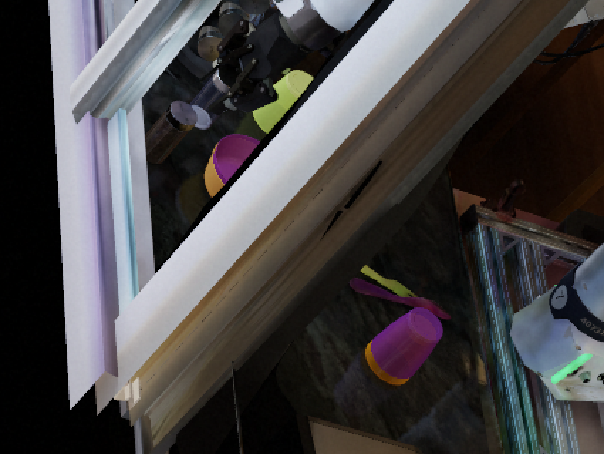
<question>how about the purple pink cup at (395, 356), is it farther than 5.7 meters from the camera
1: Yes
2: No</question>
<answer>2</answer>
<question>In this photo, does pixel (601, 306) lie less than 8.8 meters from the point the shot was taken from?
1: Yes
2: No</question>
<answer>1</answer>
<question>From the camera, how far is pixel (199, 46)?
1: 18.23 meters
2: 4.44 meters
3: 2.19 meters
4: 8.99 meters</question>
<answer>2</answer>
<question>What's the distance to pixel (486, 246) from the camera position?
1: 7.62 meters
2: 4.64 meters</question>
<answer>2</answer>
<question>I'm checking: pixel (208, 161) further than 2.8 meters from the camera?
1: No
2: Yes</question>
<answer>2</answer>
<question>Estimate, in the real 3D scene, the distance from pixel (431, 305) to the purple pink cup at (395, 356).
1: 0.19 meters
2: 0.10 meters
3: 0.37 meters
4: 0.05 meters</question>
<answer>1</answer>
